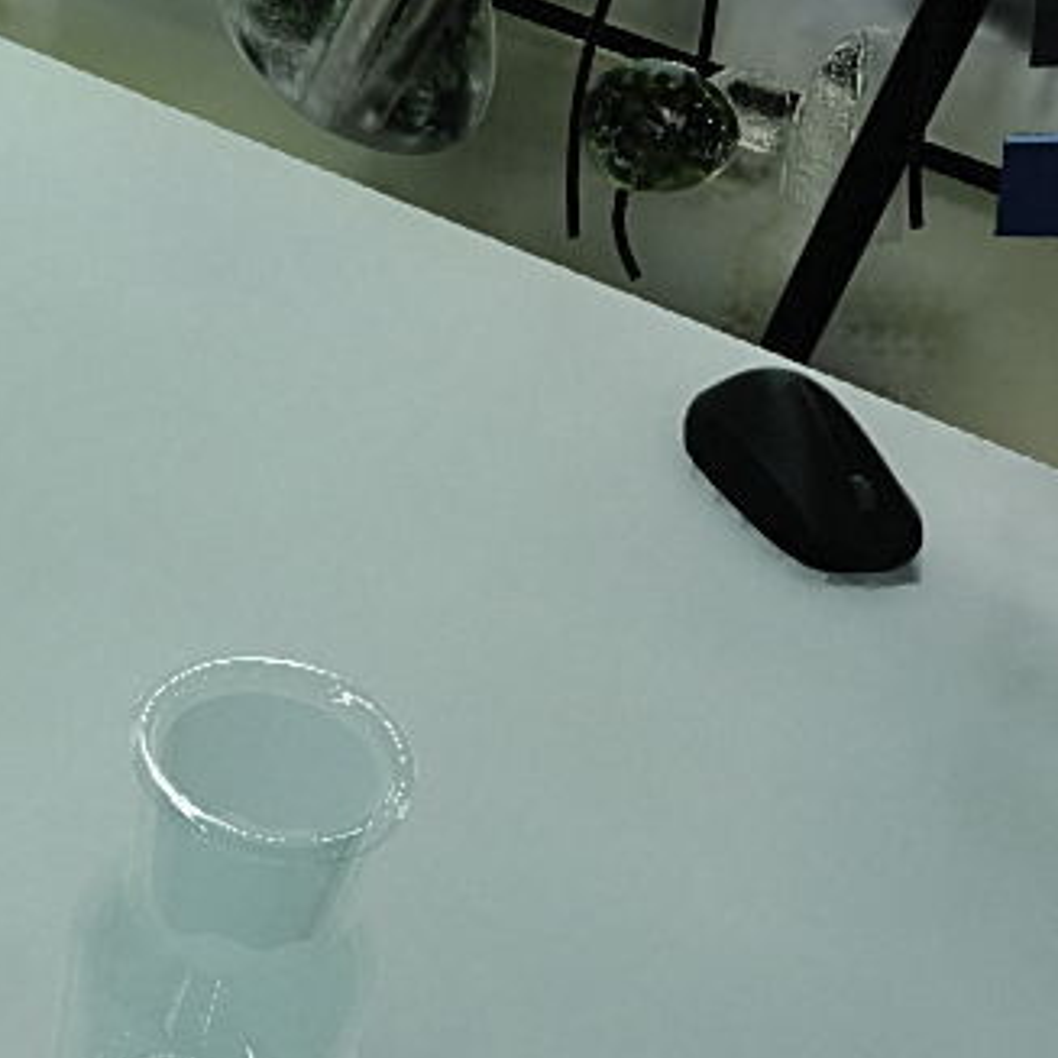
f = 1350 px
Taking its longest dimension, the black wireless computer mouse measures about 88 mm.
